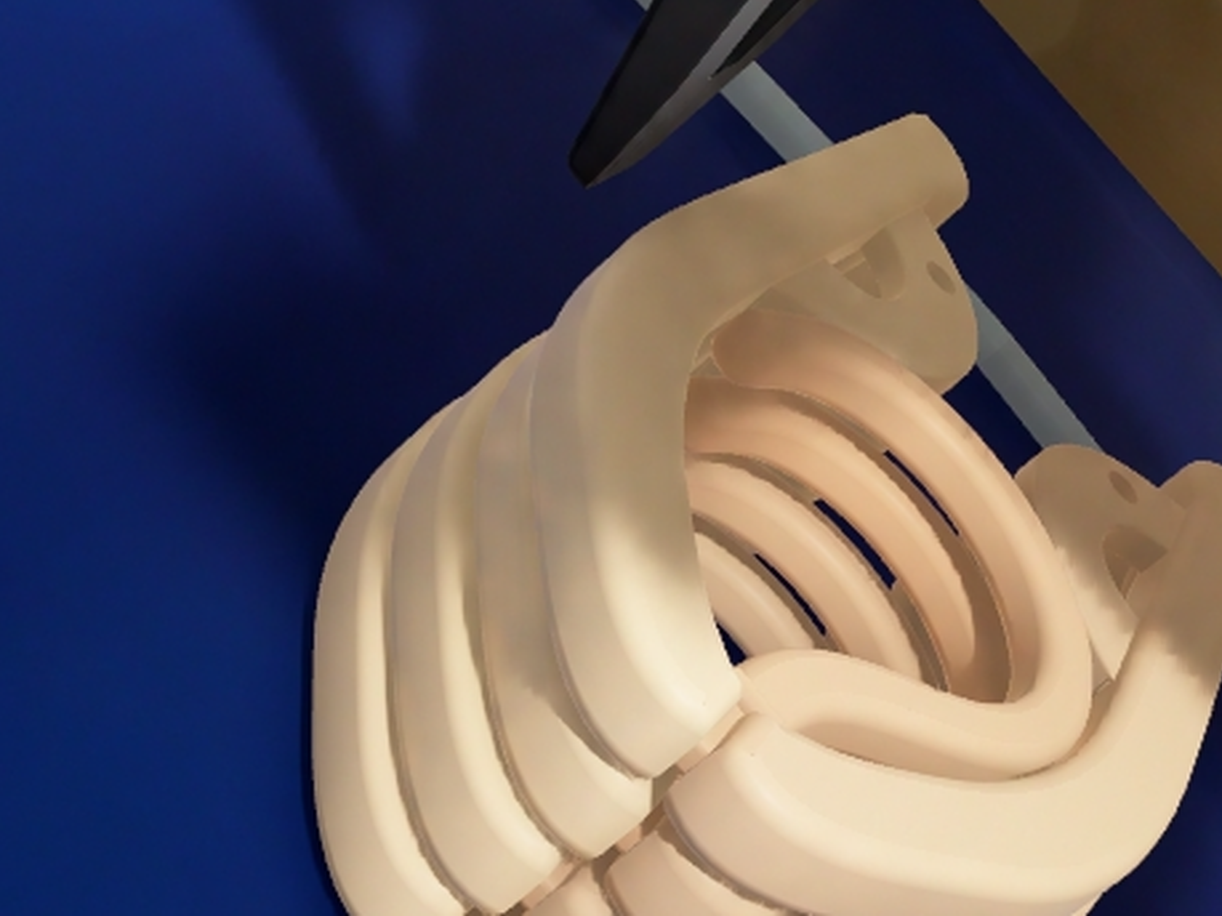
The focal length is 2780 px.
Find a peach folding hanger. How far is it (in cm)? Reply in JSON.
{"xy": [810, 794], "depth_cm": 20.6}
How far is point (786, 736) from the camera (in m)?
0.208
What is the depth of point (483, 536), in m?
0.225
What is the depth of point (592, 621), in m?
0.206
